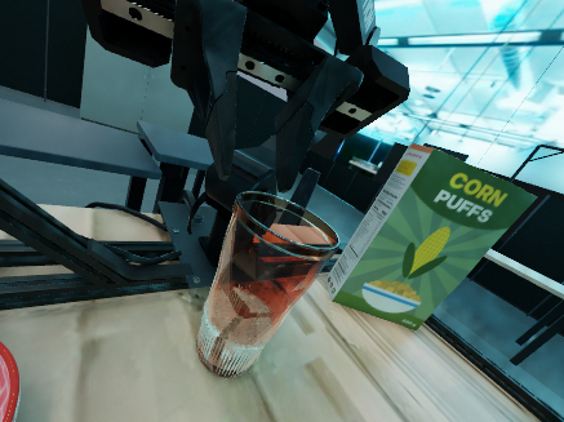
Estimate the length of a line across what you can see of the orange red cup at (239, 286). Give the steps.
Real size ≈ 16.5 cm
Edge pixels: (196, 346), (299, 206)
Size in the image = sqrt((299 - 196)^2 + (346 - 206)^2) = 174 px
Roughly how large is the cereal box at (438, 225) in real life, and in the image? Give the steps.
Real size ≈ 26.6 cm
Edge pixels: (380, 318), (476, 166)
Size in the image = sqrt((476 - 380)^2 + (318 - 166)^2) = 180 px
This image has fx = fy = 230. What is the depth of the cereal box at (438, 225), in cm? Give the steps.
Depth = focal length * real size / size in the image = 230 * 26.6 / 180 = 34.0 cm
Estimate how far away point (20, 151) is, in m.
0.557
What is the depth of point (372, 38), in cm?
30.5
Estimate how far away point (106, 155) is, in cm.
71.5
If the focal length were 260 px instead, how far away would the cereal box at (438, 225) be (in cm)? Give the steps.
Depth = focal length * real size / size in the image = 260 * 26.6 / 180 = 38.4 cm
